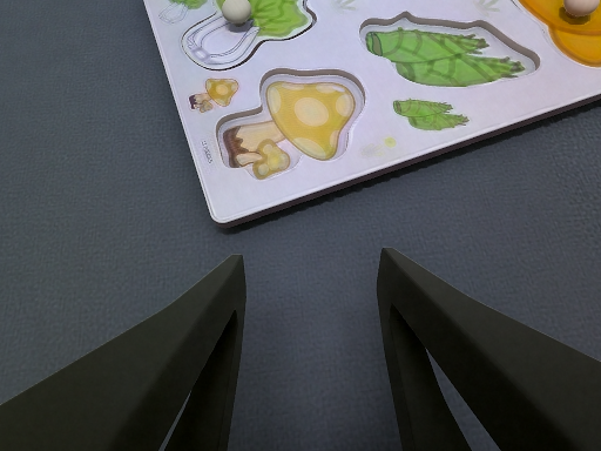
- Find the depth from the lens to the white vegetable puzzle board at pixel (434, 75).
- 16.7cm.
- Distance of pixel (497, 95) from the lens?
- 15.7cm.
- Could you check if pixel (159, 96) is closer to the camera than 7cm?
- No.
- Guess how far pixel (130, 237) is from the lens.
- 14.7cm.
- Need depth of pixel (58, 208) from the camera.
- 15.3cm.
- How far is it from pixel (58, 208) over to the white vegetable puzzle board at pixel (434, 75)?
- 17.2cm.
